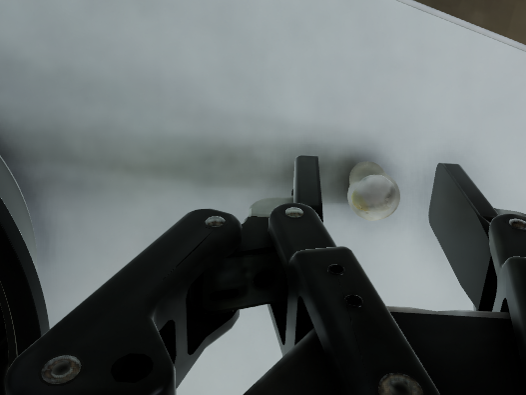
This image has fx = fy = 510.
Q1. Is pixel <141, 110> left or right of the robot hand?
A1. The lateral correction needed for pixel <141, 110> is to the left.

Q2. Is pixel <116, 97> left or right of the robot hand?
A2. The lateral correction needed for pixel <116, 97> is to the left.

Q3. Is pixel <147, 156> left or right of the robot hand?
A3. The lateral correction needed for pixel <147, 156> is to the left.

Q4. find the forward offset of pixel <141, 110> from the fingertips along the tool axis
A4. The approach-axis offset between the TCP and pixel <141, 110> is 0.010 m.

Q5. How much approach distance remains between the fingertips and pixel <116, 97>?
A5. The along-axis distance from the fingertips to pixel <116, 97> works out to 0.010 m.

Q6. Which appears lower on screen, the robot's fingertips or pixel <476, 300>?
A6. In the picture, pixel <476, 300> appears lower than the robot's fingertips.

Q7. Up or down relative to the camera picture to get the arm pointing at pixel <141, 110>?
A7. In the camera picture, the vertical way to aim at pixel <141, 110> is up.

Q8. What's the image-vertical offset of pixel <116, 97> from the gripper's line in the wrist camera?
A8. The up/down offset of pixel <116, 97> from the tool axis, in the gripper's own frame, is 0.027 m up.

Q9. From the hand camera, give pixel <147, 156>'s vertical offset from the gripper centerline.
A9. In the tool frame, the up-or-down offset from the tool line to pixel <147, 156> is 0.006 m up.

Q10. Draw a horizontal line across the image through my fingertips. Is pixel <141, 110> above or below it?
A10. Pixel <141, 110> appears above the fingertips in the image.

